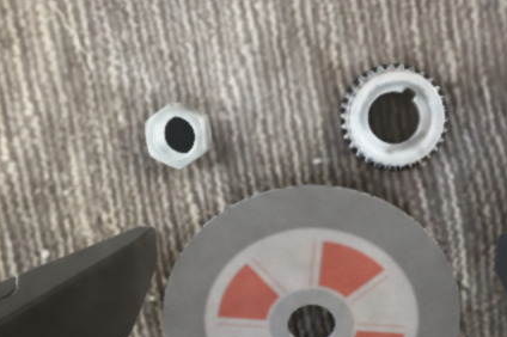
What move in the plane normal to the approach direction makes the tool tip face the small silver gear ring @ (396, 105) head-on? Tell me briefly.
It needs 2.4 cm right and 3.1 cm up.
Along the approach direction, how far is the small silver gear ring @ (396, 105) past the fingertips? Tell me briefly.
Something like 3.5 cm.
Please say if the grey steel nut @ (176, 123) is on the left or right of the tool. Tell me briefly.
That's left.
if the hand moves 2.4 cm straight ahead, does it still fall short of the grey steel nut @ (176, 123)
yes
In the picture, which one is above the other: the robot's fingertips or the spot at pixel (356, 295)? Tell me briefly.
The robot's fingertips appear above the spot at pixel (356, 295) in the picture.
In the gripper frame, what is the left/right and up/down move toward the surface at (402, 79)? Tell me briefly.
Go 2.6 cm right and 4.0 cm up.
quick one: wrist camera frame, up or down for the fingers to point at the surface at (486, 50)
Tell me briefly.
Up in the wrist-cam view.
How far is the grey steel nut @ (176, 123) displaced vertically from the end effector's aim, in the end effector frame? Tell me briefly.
I'd say 2.5 cm up.
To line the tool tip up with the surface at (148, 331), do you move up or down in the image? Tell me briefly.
Down, in the camera frame.
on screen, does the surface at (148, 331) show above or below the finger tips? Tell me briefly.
The surface at (148, 331) appears below the finger tips in the picture.
